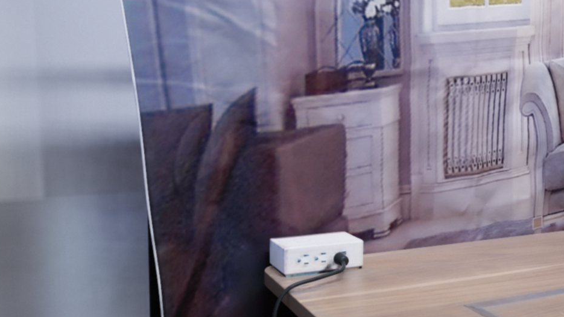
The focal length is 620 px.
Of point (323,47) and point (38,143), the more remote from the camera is point (38,143).
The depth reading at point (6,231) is 154.1 cm.
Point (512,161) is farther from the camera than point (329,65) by 19.1 cm.
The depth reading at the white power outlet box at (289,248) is 97.6 cm.
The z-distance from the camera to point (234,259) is 102.7 cm.
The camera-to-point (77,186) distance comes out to 159.2 cm.
